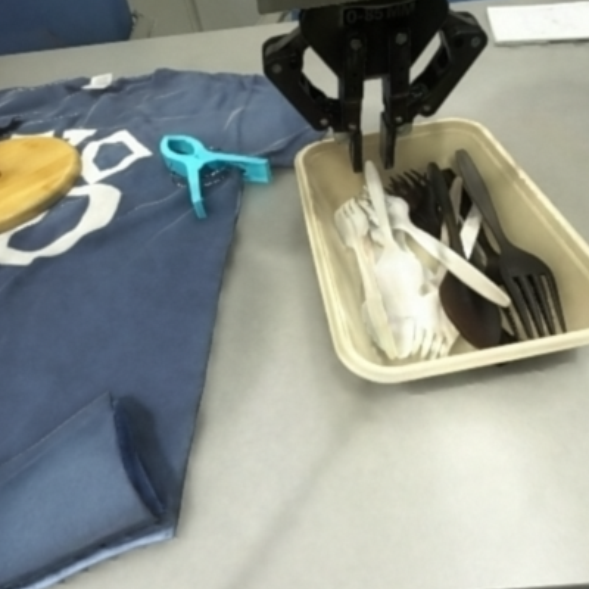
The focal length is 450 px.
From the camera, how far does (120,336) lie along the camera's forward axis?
0.31 metres

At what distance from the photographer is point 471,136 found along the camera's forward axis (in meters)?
0.34

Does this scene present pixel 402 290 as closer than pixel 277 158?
Yes

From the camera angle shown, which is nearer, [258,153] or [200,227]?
[200,227]

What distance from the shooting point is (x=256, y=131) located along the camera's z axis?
462 millimetres

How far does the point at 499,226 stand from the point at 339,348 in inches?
6.04

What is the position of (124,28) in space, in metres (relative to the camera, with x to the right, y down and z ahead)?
(-0.401, -0.633, 1.049)

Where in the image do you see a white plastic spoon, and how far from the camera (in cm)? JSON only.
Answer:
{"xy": [390, 277], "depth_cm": 29.0}

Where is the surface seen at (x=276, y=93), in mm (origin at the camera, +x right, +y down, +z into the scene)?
(-21, -238, 517)

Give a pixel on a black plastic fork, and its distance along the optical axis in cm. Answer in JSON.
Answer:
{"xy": [424, 198], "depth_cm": 32.2}

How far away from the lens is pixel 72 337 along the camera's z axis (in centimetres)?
31.7

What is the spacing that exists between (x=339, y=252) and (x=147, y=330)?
0.458 feet

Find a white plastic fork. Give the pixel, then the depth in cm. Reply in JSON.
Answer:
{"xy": [395, 218], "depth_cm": 31.7}

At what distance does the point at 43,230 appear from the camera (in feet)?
1.30

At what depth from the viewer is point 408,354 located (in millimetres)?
264

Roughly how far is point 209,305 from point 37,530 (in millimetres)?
150

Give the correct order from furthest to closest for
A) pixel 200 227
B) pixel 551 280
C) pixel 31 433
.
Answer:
1. pixel 200 227
2. pixel 31 433
3. pixel 551 280

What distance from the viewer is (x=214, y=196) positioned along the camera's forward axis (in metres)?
0.39

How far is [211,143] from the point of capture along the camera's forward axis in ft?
1.54

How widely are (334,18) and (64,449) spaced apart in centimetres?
26.4

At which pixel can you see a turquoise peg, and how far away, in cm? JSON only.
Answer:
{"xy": [177, 164], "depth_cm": 41.8}
